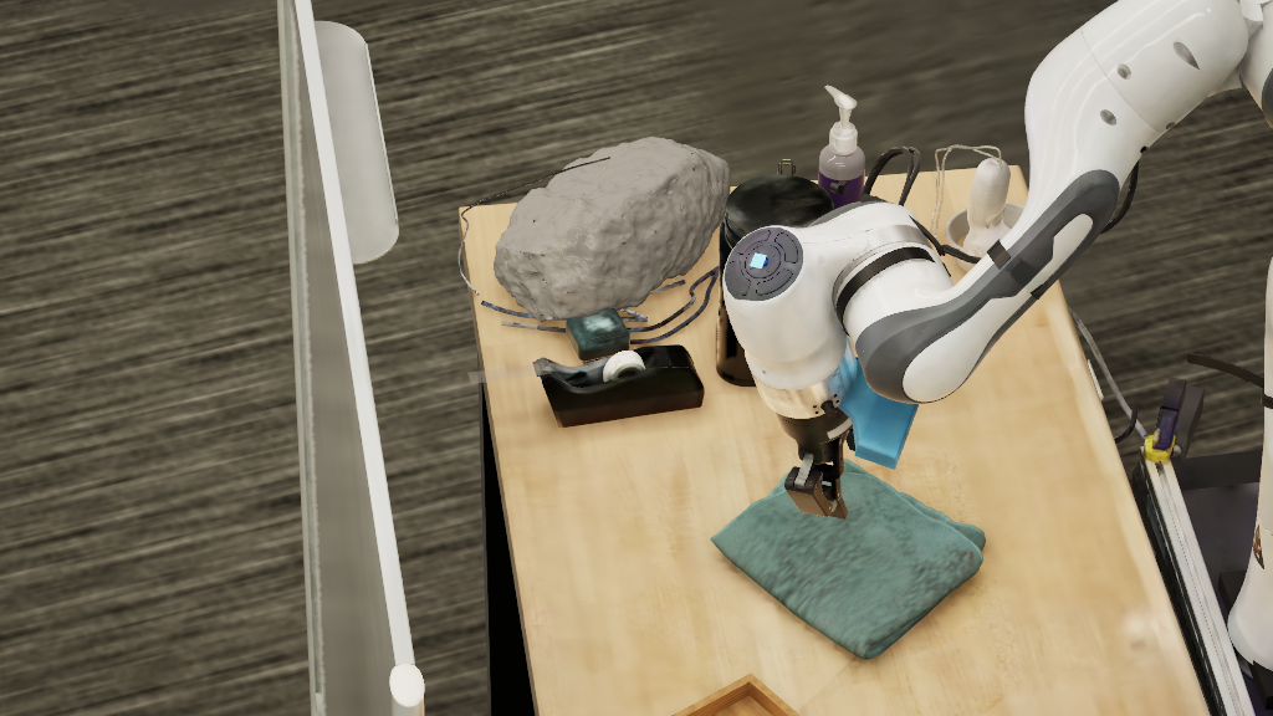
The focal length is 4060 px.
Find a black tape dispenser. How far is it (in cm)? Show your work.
Position in the image: (648, 393)
Edges: (583, 364), (592, 423)
Size in pixels = sqrt((592 - 583)^2 + (423 - 364)^2) = 60 px
Real size: about 5.9 cm
Depth = focal length * real size / size in pixels = 4060 * 5.9 / 60 = 399.2 cm
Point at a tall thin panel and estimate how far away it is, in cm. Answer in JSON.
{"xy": [369, 630], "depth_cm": 342.2}
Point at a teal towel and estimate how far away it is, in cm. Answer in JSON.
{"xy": [908, 556], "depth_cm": 374.5}
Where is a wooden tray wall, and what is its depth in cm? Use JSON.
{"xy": [737, 693], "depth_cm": 361.4}
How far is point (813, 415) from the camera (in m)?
3.439
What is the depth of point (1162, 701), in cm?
363.4
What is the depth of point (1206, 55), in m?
3.249
